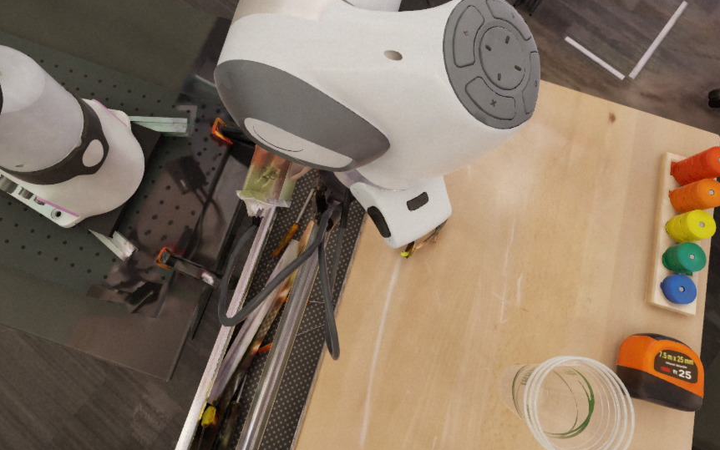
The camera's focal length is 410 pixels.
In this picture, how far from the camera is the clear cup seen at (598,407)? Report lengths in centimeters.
43.4 cm
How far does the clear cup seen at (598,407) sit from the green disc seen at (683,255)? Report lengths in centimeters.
24.9 cm
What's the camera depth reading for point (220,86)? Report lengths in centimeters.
22.8 cm
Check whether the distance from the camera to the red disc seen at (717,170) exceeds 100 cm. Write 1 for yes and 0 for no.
0
